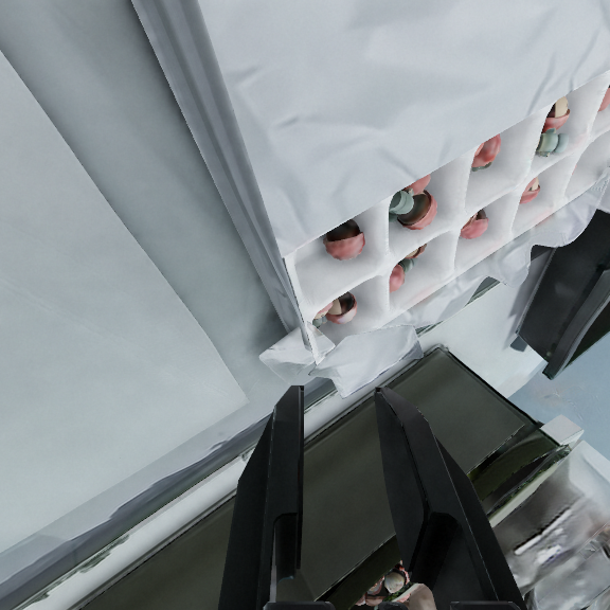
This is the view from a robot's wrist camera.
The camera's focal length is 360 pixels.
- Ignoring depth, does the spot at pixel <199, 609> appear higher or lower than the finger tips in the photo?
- lower
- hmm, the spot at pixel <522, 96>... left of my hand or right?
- right
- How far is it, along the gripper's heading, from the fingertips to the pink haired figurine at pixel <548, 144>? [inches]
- approx. 4.3 inches
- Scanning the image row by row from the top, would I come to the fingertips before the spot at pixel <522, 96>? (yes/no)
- no
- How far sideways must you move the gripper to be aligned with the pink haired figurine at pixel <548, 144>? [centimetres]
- right by 11.9 centimetres
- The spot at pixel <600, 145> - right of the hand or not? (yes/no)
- yes
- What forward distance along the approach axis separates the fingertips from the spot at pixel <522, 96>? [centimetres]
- approx. 7.2 centimetres
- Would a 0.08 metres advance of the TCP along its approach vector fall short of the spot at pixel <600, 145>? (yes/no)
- yes
